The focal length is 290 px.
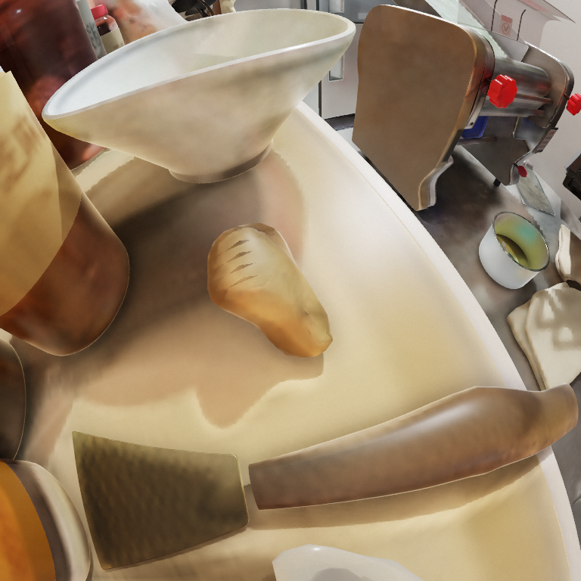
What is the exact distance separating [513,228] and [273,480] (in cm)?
60.9

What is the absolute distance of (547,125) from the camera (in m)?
0.342

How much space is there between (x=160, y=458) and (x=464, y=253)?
54.9cm

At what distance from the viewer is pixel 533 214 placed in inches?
20.25

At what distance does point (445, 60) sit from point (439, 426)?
0.417 metres

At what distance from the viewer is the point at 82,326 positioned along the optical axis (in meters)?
0.099

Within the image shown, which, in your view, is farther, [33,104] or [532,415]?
[33,104]

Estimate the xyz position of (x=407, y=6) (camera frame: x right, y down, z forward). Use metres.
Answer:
(0.193, -0.469, 0.284)

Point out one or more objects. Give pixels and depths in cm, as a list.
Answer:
- steel cup (537,260): 40.9 cm
- dough sheeter (409,84): 34.4 cm
- scraper (471,442): 6.9 cm
- white bowl (175,113): 7.6 cm
- ginger root (274,293): 8.4 cm

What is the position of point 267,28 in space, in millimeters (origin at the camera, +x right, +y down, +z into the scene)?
(-16, -181, 142)

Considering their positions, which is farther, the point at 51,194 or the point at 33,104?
the point at 33,104

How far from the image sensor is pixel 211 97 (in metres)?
0.074

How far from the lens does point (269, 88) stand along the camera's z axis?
8.2 centimetres

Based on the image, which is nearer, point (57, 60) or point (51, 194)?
point (51, 194)

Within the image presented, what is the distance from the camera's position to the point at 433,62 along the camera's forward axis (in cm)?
27.6

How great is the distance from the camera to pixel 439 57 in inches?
10.27

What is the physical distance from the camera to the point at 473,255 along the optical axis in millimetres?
467

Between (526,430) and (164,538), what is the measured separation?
0.134 metres
